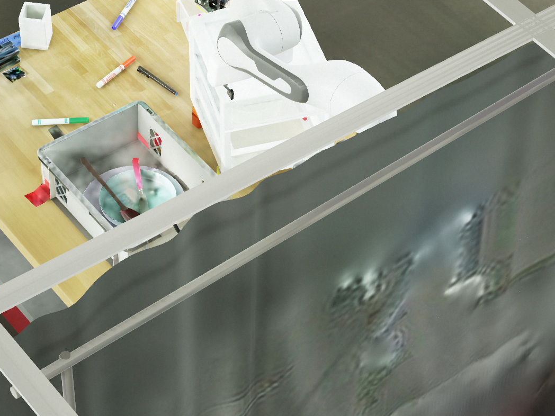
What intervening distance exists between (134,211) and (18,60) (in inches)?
24.33

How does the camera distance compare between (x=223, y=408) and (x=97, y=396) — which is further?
(x=223, y=408)

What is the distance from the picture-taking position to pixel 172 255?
3182mm

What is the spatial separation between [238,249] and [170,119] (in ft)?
4.875

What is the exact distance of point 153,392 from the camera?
11.140 ft

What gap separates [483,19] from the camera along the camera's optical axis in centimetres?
621.2

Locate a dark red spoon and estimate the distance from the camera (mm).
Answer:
(125,210), 4526 mm

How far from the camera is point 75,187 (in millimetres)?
4431

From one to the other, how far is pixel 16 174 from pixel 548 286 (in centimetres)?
131.9

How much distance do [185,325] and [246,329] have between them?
0.173 m

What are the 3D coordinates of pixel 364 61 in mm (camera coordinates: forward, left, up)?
(6064, -271, 460)

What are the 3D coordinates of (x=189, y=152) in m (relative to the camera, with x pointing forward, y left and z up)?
(4.512, 0.204, 0.129)

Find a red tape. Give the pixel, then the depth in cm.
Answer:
[40,193], 457.9 cm

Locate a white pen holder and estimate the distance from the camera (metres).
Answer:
(30, 36), 4.908 metres

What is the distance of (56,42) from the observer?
4960 millimetres

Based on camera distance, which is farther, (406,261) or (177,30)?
(177,30)

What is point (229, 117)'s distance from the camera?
4.402 m

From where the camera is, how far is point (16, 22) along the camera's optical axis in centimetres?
615.9

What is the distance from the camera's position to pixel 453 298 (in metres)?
3.911

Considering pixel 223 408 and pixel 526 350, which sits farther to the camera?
pixel 526 350
